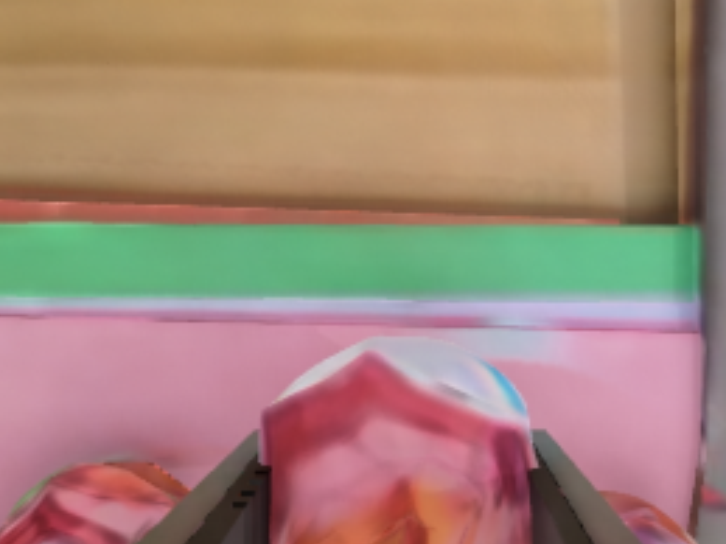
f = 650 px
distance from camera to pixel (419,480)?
Somewhere near 9.0 centimetres.
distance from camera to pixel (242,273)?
Somewhere near 15.4 centimetres.
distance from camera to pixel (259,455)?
Somewhere near 10.3 centimetres.
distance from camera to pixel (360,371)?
Somewhere near 9.7 centimetres.
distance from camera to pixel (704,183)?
Somewhere near 13.4 centimetres.
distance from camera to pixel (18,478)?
Somewhere near 17.0 centimetres.
